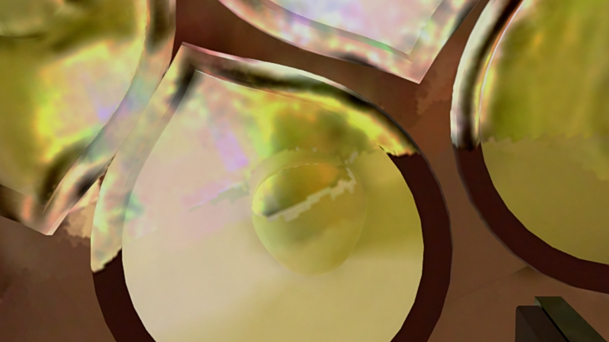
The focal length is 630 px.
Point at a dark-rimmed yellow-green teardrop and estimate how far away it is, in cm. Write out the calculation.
Location: (237, 246)
Edges: (112, 161), (428, 337)
Size in pixels = sqrt((428 - 112)^2 + (337 - 161)^2) = 362 px
Physical size: about 6.9 cm
Depth = focal length * physical size / size in pixels = 630 * 6.9 / 362 = 12.0 cm
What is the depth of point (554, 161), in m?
0.122
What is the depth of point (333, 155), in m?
0.120
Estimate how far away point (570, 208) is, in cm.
12.3
